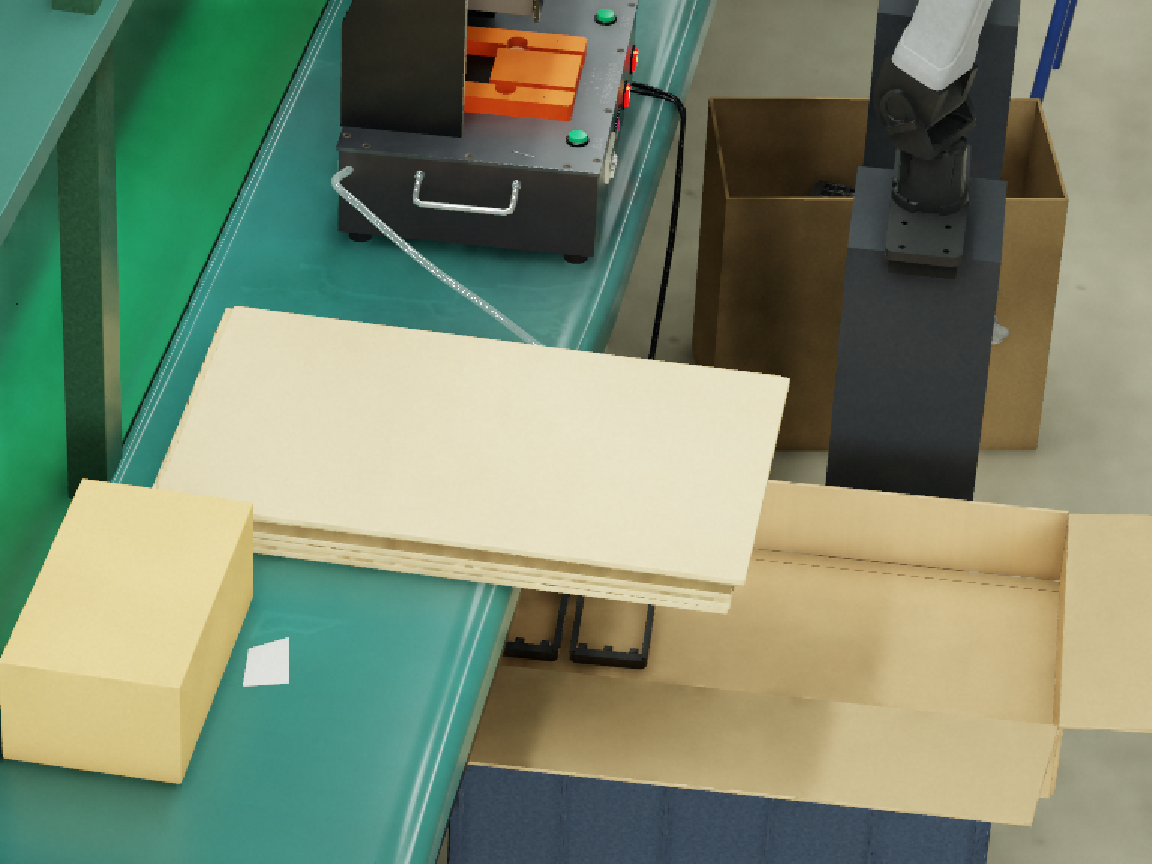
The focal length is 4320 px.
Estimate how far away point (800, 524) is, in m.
3.978
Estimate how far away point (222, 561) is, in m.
3.353
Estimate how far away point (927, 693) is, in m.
3.838
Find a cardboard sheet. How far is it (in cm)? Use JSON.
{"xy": [674, 495], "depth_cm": 354.6}
